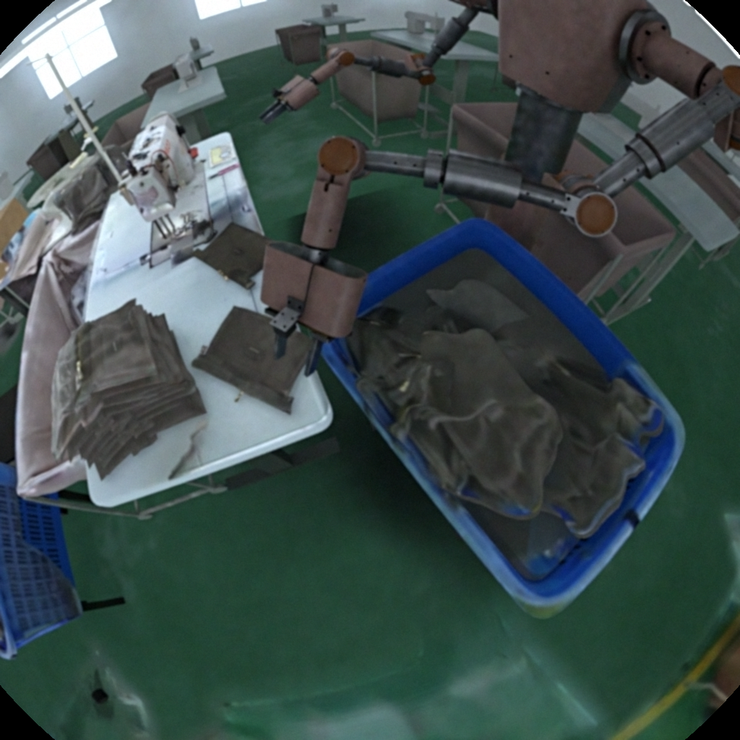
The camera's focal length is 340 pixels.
> In this image, is the pouch near (111, 342) over 7.2 in away from the camera? Write 1 for yes and 0 for no.
1
> At what distance from the camera does point (133, 403) appear (inches)?
around 16.7 in
> Does point (622, 204) fall at a range of less than 90 in from the camera? Write 1 for yes and 0 for no.
1
> camera to the white sewing machine near (157, 189) longer than camera to point (319, 329)? Write 1 for yes and 0 for no.
1
> Q: distance between the pouch near (111, 342) and point (273, 260) (inches)?
around 12.2 in
